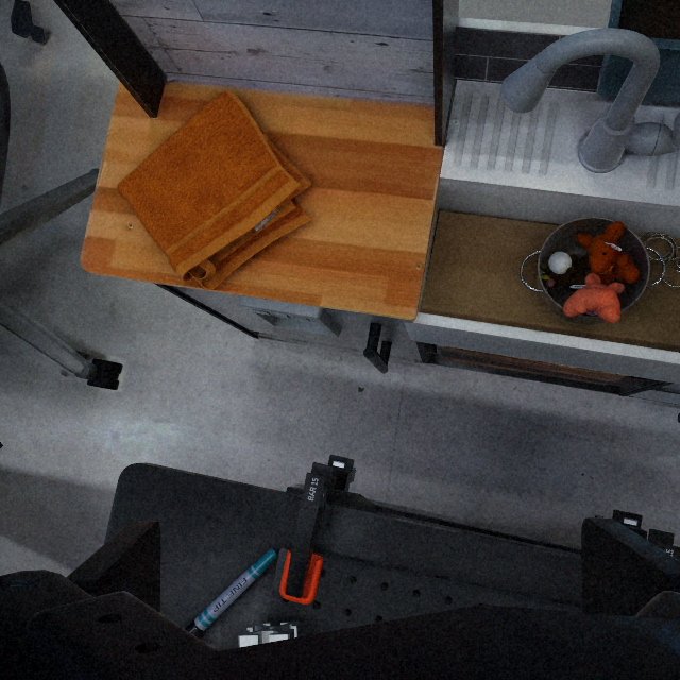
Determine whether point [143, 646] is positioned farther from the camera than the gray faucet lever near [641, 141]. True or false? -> False
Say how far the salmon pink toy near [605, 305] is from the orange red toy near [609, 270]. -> About 2.9 inches
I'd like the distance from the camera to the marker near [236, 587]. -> About 22.0 inches
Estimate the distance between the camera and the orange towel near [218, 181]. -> About 30.0 inches
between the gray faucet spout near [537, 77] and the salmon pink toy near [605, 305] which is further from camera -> The salmon pink toy
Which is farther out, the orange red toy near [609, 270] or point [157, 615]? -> The orange red toy near [609, 270]
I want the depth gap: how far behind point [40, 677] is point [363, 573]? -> About 18.7 inches
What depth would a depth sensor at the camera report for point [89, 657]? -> About 2.5 inches
